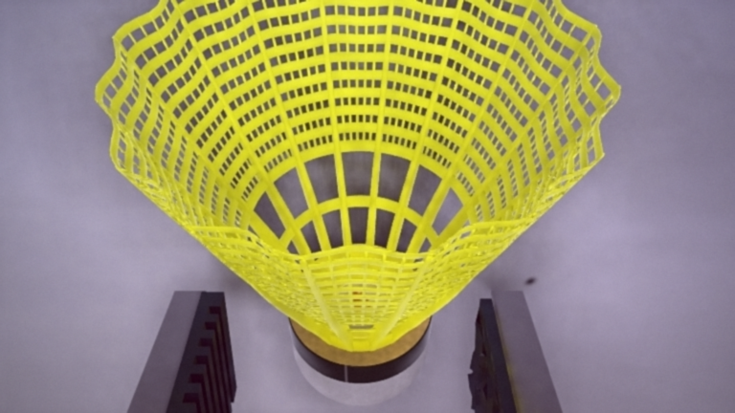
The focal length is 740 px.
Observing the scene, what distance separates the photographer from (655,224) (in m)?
0.147

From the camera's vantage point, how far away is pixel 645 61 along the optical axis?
0.128 metres

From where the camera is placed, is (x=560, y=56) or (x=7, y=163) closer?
(x=560, y=56)

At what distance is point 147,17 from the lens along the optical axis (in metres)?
0.102

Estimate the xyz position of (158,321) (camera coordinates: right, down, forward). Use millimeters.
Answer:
(-45, 25, 159)

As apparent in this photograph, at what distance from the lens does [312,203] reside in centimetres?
13.2

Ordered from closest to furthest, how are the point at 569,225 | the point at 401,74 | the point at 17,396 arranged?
the point at 401,74 < the point at 569,225 < the point at 17,396

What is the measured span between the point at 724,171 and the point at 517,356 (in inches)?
2.28

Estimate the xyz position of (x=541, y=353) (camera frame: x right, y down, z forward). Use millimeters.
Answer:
(28, 24, 119)

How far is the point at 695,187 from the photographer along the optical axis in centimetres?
14.2

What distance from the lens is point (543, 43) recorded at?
107 mm

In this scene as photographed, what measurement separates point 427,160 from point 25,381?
0.356 feet

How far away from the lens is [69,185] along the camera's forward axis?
14.1 cm

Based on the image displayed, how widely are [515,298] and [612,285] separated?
0.116ft

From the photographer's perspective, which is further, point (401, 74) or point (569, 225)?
point (569, 225)

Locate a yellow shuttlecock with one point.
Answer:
[369, 316]

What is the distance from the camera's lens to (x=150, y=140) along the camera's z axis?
0.136m
